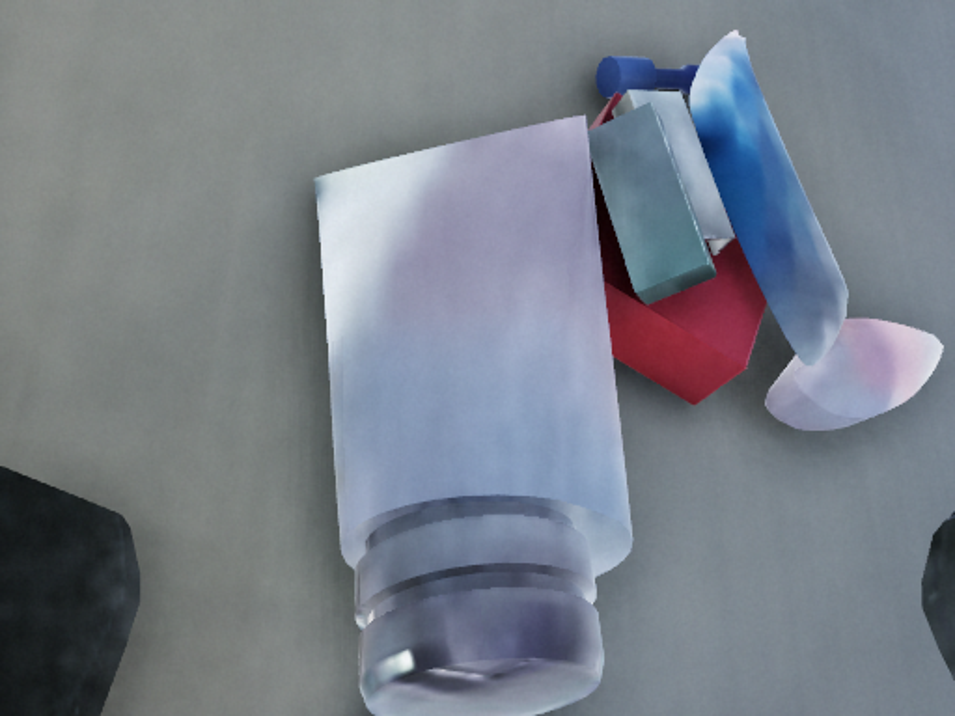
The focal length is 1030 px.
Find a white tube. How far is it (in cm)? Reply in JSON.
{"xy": [508, 267], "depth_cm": 14.3}
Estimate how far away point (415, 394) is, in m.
0.13
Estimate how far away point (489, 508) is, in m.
0.12
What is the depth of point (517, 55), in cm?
20.7
